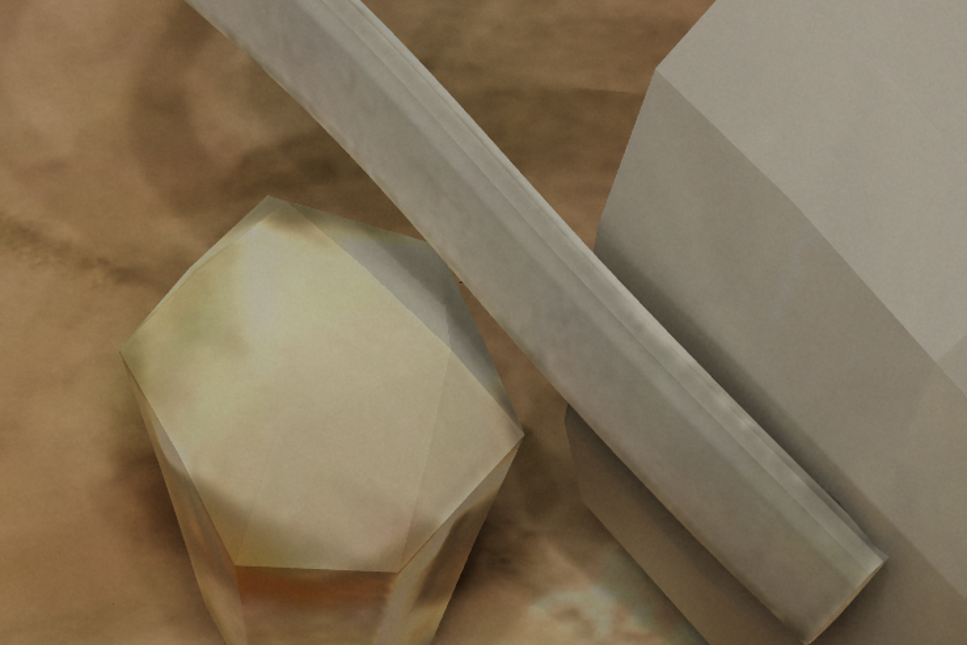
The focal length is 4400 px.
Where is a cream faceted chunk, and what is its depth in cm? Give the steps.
Position in the image: (345, 505)
Endpoints: (174, 509), (496, 368)
Span in pixels = √((496 − 174)² + (509 − 368)²) = 352 px
True span ≈ 3.8 cm
Depth = focal length × true span / span in pixels = 4400 × 3.8 / 352 = 47.5 cm
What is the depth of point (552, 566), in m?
0.50
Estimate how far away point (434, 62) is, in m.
0.58
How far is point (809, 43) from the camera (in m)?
0.44
